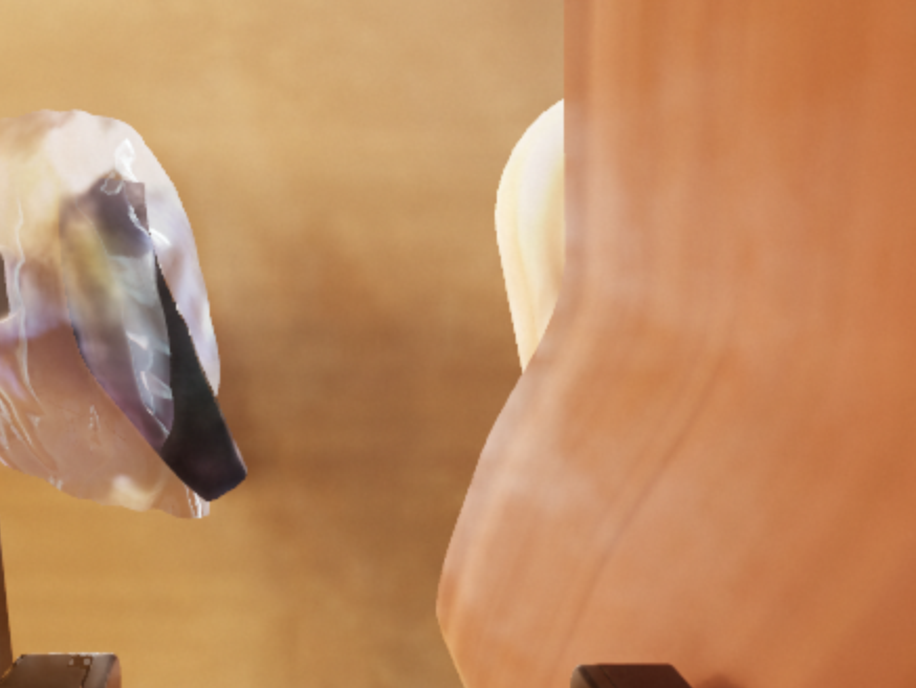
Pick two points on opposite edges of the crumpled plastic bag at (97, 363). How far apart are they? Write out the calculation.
Actual span ≈ 14.4 cm
Edges: (40, 111), (131, 509)
Span in the image = √((131 − 40)² + (509 − 111)²) = 408 px
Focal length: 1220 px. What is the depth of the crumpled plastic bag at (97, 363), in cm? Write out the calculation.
Distance from the camera = focal length × actual span / span in the image = 1220 × 14.4 / 408 = 43.1 cm
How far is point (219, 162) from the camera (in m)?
0.45
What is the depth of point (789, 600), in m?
0.08
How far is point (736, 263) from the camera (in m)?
0.11
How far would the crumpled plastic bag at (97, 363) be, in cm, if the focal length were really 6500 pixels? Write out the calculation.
Distance from the camera = focal length × actual span / span in the image = 6500 × 14.4 / 408 = 229.4 cm
